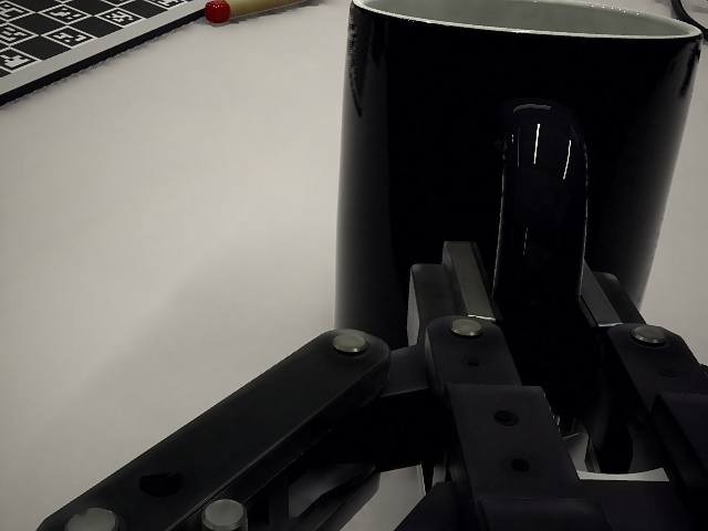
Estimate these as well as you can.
Input: Work out how far the surface at (328, 45) is from the camera's viewpoint. Roughly is fine.
Output: 0.46 m.
Input: Work out how far the surface at (568, 83) is from the camera's viewpoint. Roughly is fine.
Output: 0.16 m.
Input: Work out how far the surface at (516, 498) is from the camera's viewpoint. Roughly is fine.
Output: 0.08 m.
